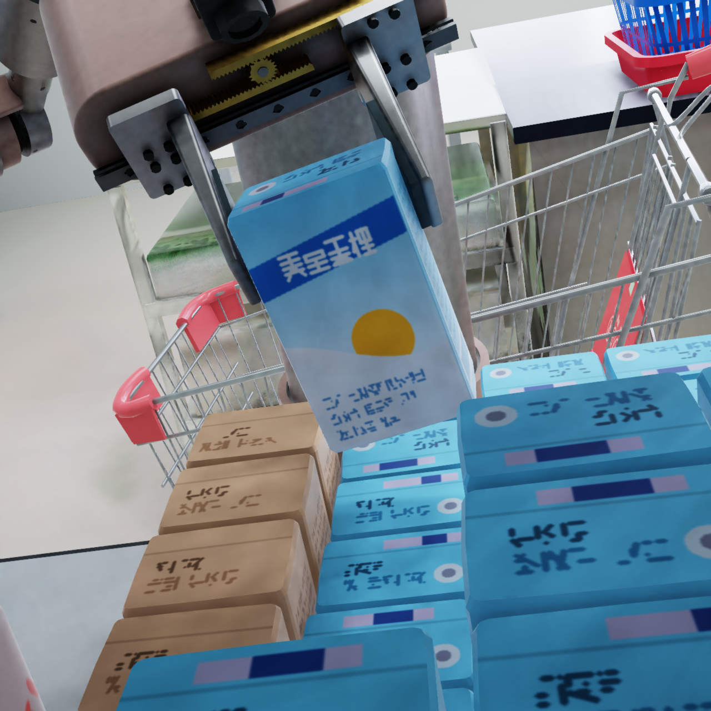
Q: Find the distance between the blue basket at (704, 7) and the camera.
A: Around 132.0 centimetres.
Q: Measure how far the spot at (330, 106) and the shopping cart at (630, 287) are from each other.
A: Around 63.5 centimetres.
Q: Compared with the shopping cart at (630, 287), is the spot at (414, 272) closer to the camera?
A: Yes.
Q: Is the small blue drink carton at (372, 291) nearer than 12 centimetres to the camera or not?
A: No.
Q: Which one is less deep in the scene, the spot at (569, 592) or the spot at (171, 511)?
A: The spot at (569, 592).
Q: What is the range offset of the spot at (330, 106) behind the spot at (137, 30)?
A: Around 28.9 centimetres.
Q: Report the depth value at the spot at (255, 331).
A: Around 155.0 centimetres.
